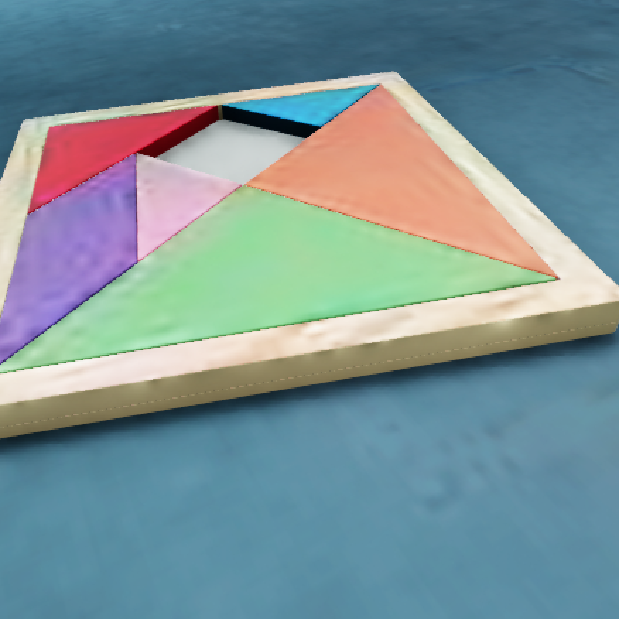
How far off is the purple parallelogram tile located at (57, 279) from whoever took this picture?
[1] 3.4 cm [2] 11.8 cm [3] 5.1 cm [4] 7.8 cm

2

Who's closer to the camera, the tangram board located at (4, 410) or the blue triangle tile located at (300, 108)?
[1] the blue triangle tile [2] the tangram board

2

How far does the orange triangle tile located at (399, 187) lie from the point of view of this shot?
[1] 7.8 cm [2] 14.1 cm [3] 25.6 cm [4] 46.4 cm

2

